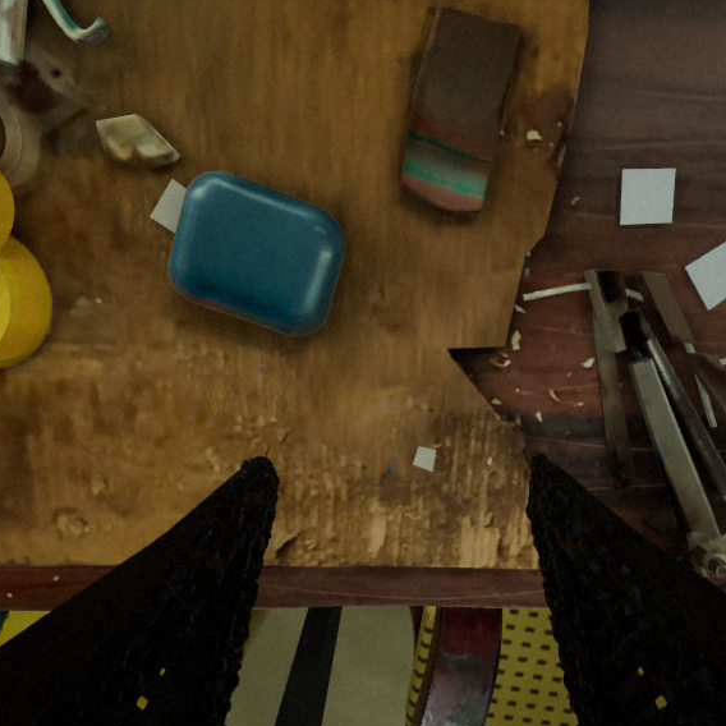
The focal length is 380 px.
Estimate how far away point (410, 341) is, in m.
0.146
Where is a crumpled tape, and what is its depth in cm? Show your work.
Position in the image: (150, 154)
Edge pixels: (118, 161), (152, 126)
Apparent size = √((152 − 118)² + (161 − 126)²) = 49 px
Physical size ≈ 1.7 cm
Distance from the camera = focal length × physical size ÷ apparent size = 380 × 1.7 ÷ 49 = 13.2 cm
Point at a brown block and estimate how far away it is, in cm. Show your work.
Position in the image: (463, 100)
Edge pixels: (411, 103), (500, 123)
Apparent size = √((500 − 411)² + (123 − 103)²) = 91 px
Physical size ≈ 3.1 cm
Distance from the camera = focal length × physical size ÷ apparent size = 380 × 3.1 ÷ 91 = 12.9 cm
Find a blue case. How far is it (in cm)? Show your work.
Position in the image: (292, 261)
Edge pixels: (176, 225), (337, 280)
Apparent size = √((337 − 176)² + (280 − 225)²) = 170 px
Physical size ≈ 5.3 cm
Distance from the camera = focal length × physical size ÷ apparent size = 380 × 5.3 ÷ 170 = 11.8 cm
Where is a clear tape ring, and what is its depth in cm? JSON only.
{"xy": [14, 162], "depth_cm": 12.5}
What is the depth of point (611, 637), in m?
0.075
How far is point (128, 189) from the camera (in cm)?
13.7
